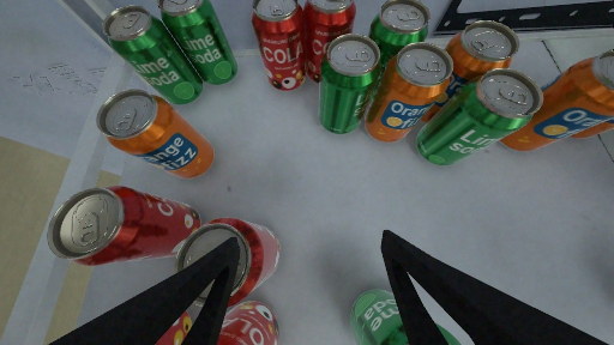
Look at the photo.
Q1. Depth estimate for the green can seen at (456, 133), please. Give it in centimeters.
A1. Somewhere near 21.1 cm.

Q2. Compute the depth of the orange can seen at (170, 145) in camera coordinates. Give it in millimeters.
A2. Somewhere near 205 mm.

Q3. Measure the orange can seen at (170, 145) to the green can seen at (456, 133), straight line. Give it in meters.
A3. Just about 0.304 m.

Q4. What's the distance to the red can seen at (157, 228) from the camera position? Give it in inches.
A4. It's about 7.1 in away.

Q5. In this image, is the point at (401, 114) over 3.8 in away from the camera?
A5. yep

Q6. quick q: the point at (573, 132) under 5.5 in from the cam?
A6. nope

